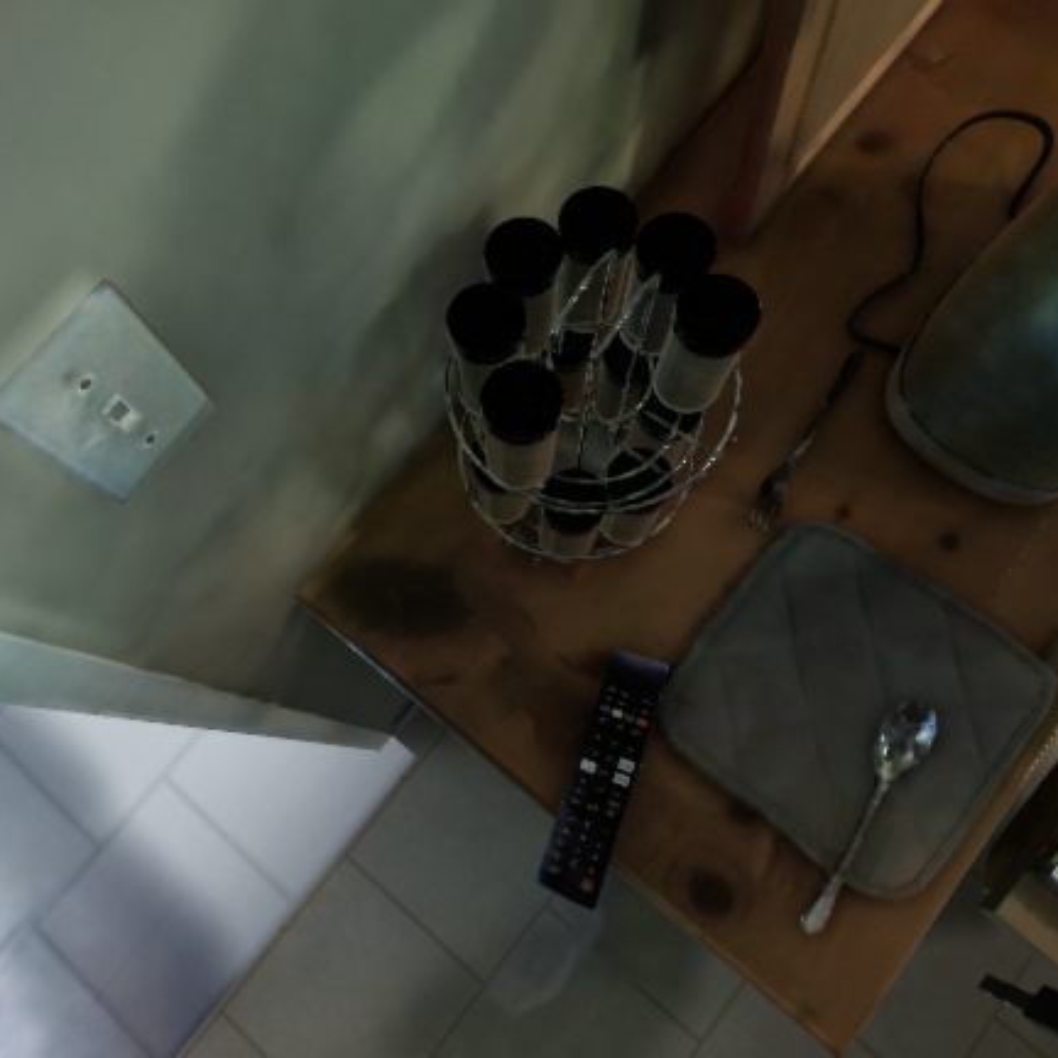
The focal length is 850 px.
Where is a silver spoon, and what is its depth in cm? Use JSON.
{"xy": [902, 735], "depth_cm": 59.2}
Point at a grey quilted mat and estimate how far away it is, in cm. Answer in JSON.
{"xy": [794, 691], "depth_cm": 61.0}
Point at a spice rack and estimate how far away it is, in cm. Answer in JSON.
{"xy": [598, 446], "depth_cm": 68.4}
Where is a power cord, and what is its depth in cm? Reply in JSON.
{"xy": [1044, 126], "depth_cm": 68.3}
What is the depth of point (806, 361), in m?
0.69
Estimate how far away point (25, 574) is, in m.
0.39
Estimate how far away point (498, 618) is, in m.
0.66
